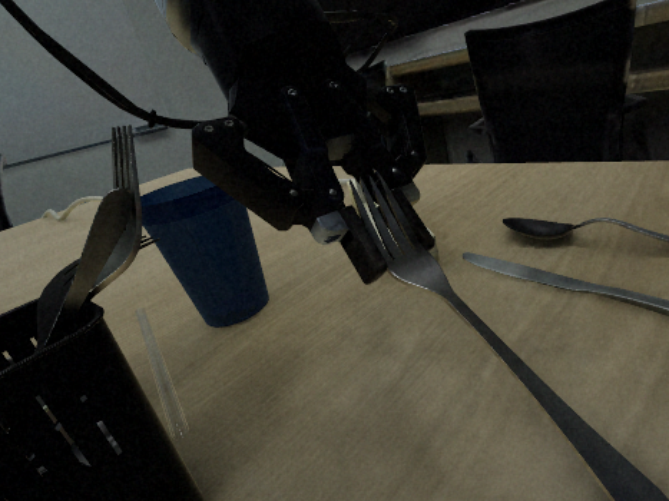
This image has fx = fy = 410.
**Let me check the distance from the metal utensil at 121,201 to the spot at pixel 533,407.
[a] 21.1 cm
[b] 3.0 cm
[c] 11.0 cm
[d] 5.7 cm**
[a]

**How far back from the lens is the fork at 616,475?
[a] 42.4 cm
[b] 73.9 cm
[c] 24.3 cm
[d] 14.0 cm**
[d]

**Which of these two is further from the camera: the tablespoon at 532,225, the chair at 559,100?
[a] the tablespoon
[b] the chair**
[b]

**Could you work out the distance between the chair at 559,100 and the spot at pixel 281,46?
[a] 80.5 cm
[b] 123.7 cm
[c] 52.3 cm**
[b]

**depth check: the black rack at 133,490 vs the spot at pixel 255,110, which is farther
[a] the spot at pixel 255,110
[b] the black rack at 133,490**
[a]

